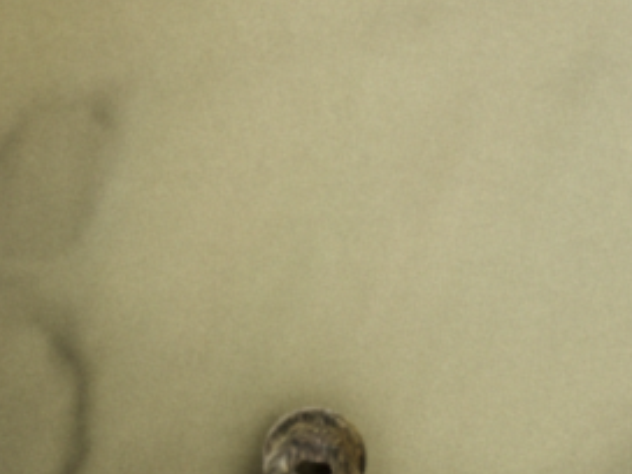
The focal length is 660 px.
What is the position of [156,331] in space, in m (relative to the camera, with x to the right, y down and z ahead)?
(-0.024, 0.013, 0.102)

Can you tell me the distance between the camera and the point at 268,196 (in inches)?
3.84

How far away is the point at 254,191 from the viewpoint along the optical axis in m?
0.097

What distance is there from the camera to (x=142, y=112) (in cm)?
9.5

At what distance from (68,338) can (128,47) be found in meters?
0.044

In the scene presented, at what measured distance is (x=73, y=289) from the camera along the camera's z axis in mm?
102

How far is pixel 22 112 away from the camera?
96mm

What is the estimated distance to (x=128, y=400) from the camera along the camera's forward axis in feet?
0.344

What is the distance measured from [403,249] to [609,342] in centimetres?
3.4

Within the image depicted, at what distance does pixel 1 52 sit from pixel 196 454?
66 millimetres

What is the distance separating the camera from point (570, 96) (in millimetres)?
93

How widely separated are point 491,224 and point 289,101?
1.37 inches

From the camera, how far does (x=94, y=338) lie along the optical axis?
10.3 cm

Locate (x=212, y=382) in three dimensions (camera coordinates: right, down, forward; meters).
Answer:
(-0.015, 0.021, 0.104)
